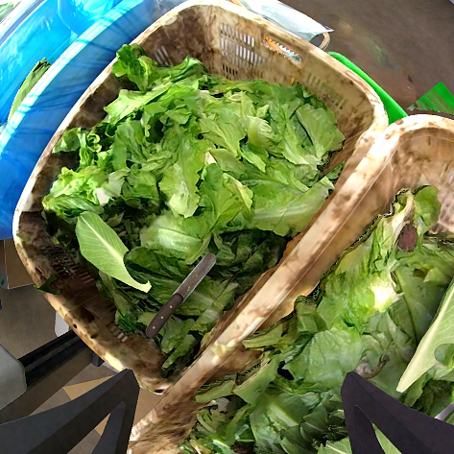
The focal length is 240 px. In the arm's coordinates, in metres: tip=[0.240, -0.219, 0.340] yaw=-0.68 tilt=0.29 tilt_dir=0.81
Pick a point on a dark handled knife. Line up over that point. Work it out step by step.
Dark handled knife: at (187, 288)
Where the gripper would land: (239, 273)
Gap right in the picture ≈ -0.083 m
Gap up in the picture ≈ -0.023 m
Picture right, in the arm's axes = (cos(yaw), sin(yaw)) = (cos(-0.68), sin(-0.68)) = (0.778, -0.629)
Picture up, in the arm's axes = (-sin(yaw), cos(yaw)) = (0.629, 0.778)
Move = gap right × picture right + gap up × picture up = -0.083 × (0.778, -0.629) + (-0.023) × (0.629, 0.778) = (-0.079, 0.034) m
New position = tip + move = (0.240, -0.219) + (-0.079, 0.034) = (0.161, -0.185) m
Distance to move = √((-0.079)² + 0.034²) = 0.086 m
Lined up before the move (within 0.02 m)? 0.086 ≥ 0.02, so no
